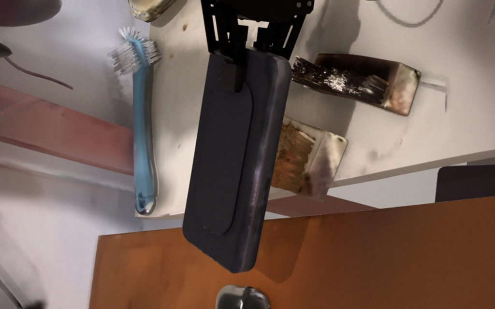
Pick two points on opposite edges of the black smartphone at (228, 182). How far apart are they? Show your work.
Real size ≈ 16.5 cm
Edges: (213, 260), (254, 47)
Size in pixels = √((254 - 213)² + (260 - 47)²) = 217 px
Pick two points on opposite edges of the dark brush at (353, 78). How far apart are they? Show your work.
Real size ≈ 3.5 cm
Edges: (348, 98), (360, 55)
Size in pixels = √((360 - 348)² + (98 - 55)²) = 45 px
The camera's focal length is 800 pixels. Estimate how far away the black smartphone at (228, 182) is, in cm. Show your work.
Distance from the camera = focal length × real size / size in pixels = 800 × 16.5 / 217 = 60.8 cm
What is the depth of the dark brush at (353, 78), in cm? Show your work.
Distance from the camera = focal length × real size / size in pixels = 800 × 3.5 / 45 = 62.2 cm
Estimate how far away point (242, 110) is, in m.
0.579
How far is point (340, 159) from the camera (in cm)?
65.0
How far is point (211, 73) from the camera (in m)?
0.615
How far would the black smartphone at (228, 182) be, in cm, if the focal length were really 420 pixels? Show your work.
Distance from the camera = focal length × real size / size in pixels = 420 × 16.5 / 217 = 31.9 cm
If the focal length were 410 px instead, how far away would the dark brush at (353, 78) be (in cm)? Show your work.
Distance from the camera = focal length × real size / size in pixels = 410 × 3.5 / 45 = 31.9 cm
